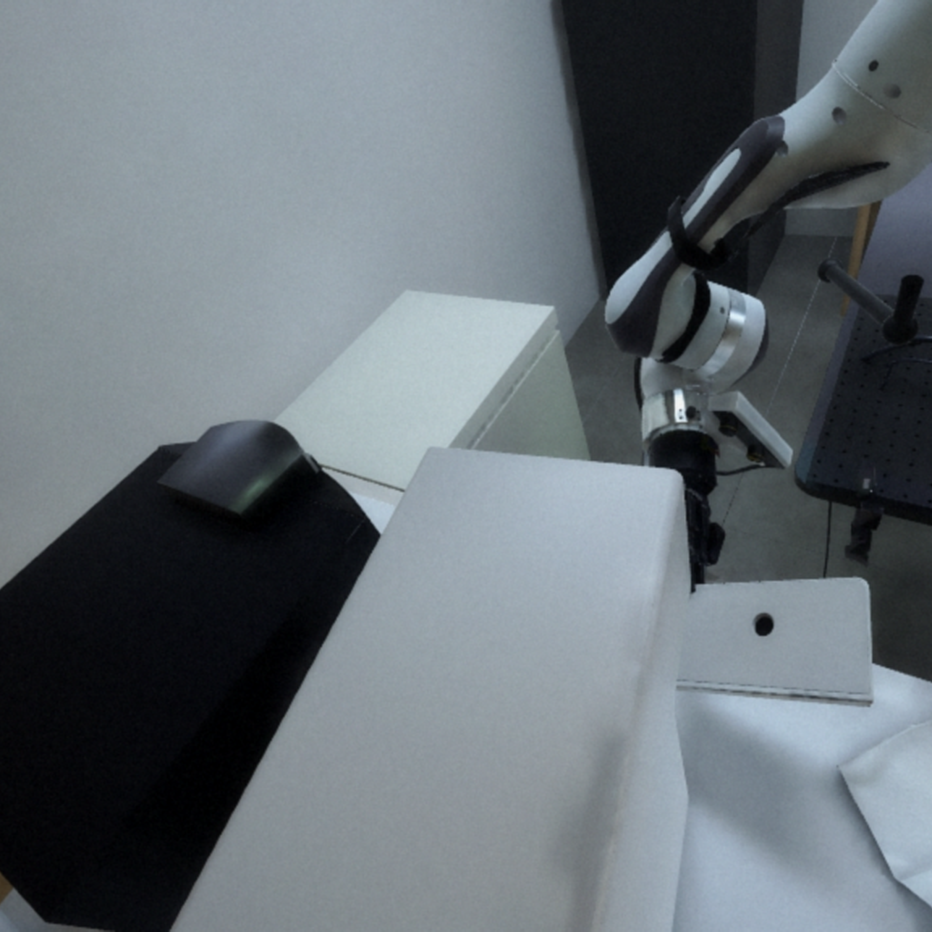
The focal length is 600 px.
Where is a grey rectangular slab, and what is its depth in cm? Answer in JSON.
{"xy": [767, 628], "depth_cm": 53.6}
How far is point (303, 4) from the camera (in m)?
1.215
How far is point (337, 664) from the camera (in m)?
0.312
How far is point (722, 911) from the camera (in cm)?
51.8
